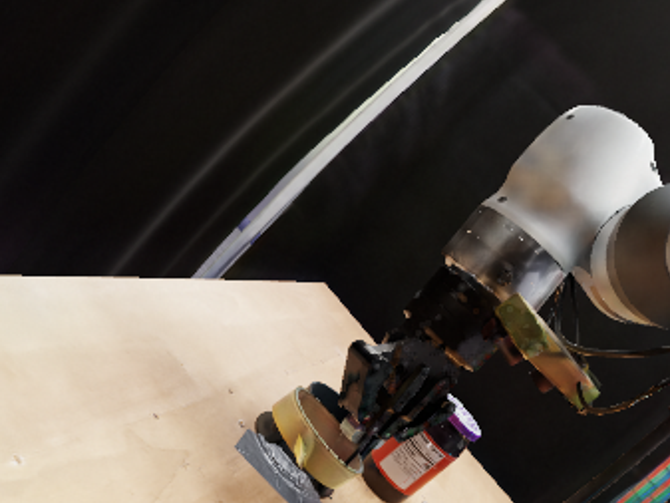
depth from camera for the point at (454,338)
I need it in inches.
Looks like 18.8 in.
depth from camera for the point at (583,315)
I need it in inches.
Looks like 44.9 in.
depth from camera for the point at (130,368)
I need it in inches.
Looks like 21.0 in.
